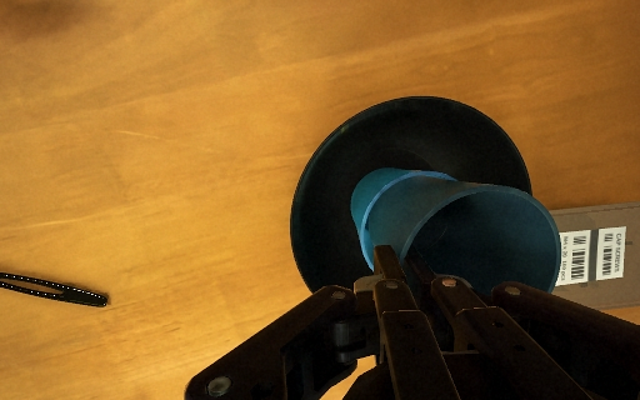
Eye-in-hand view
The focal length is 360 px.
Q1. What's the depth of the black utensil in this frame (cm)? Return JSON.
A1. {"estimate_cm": 29}

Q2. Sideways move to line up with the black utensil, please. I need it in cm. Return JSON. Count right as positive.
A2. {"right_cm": -24}

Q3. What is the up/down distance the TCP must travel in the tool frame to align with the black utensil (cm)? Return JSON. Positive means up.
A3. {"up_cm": -8}

